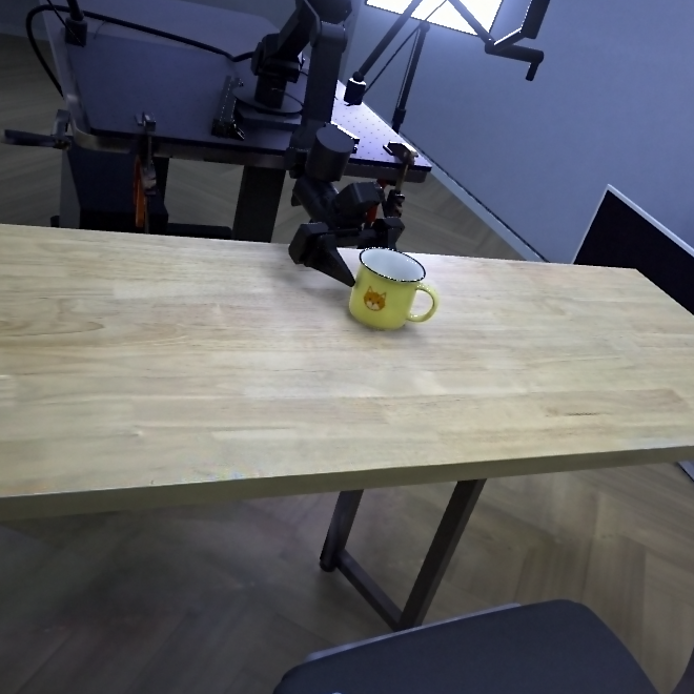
Could you check which is nearer to the camera, the yellow mug seen at column 383, row 283 or the surface at column 79, row 53?
(A) the yellow mug seen at column 383, row 283
(B) the surface at column 79, row 53
(A) the yellow mug seen at column 383, row 283
checking depth order, the surface at column 493, row 549 or the surface at column 236, row 315 nearer the camera?
(A) the surface at column 236, row 315
(B) the surface at column 493, row 549
(A) the surface at column 236, row 315
Under 2 meters from the camera, the surface at column 511, row 436?
(A) No
(B) Yes
(B) Yes
From where this photo was taken, how far away is the surface at column 674, row 320?
(A) 2.2 meters
(B) 1.3 meters
(B) 1.3 meters
What's the depth of the surface at column 614, row 472 in this frame?
(A) 4.5 meters
(B) 2.1 meters
(C) 9.7 meters
(D) 1.0 meters
(B) 2.1 meters
From this vantage point, how far off is the surface at column 443, row 556?
(A) 5.1 meters
(B) 2.0 meters
(C) 1.3 meters
(D) 3.2 meters
(C) 1.3 meters
